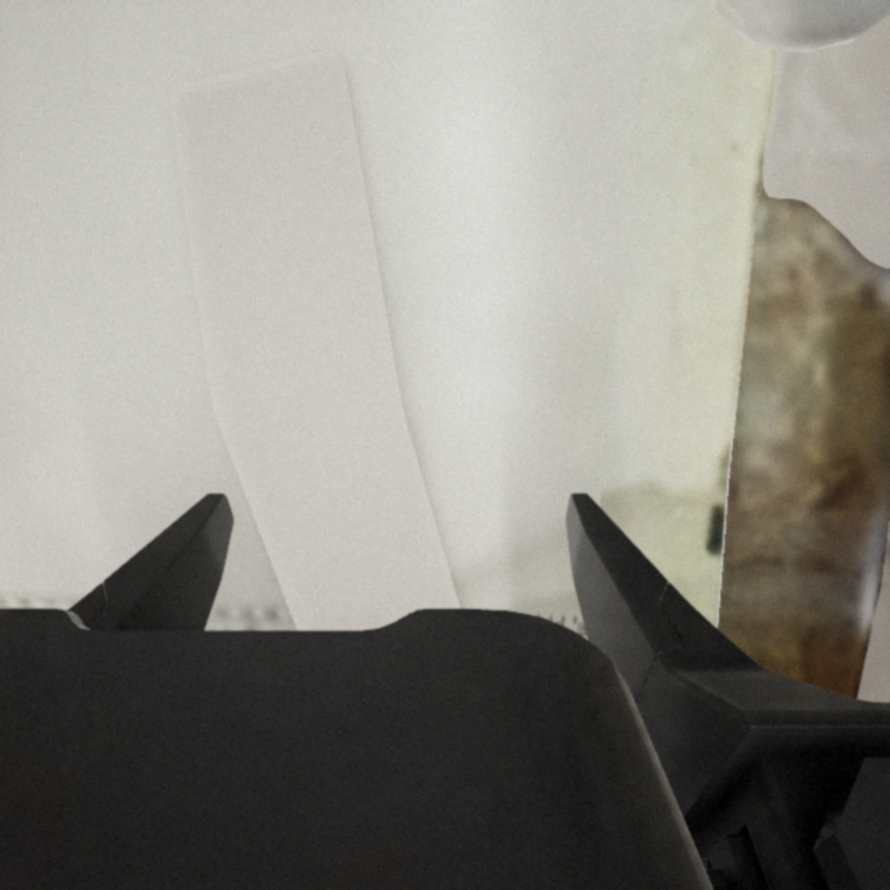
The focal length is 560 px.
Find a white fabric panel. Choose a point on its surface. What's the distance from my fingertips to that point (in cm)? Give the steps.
Where the fingertips would meet: at (399, 507), depth ≈ 14.5 cm
White fabric panel: at (378, 538), depth ≈ 22.9 cm
Ahead = object depth - fingertip depth = 22.9 - 14.5 = 8.4 cm
Right of the fingertips ≈ -1.5 cm
Down from the fingertips ≈ 2.2 cm
Distance = sqrt(ahead^2 + right^2 + down^2) = sqrt(8.4^2 + (-1.5)^2 + 2.2^2) = 8.8 cm
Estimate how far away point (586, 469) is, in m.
0.228
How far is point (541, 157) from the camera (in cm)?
21.0
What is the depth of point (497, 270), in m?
0.216
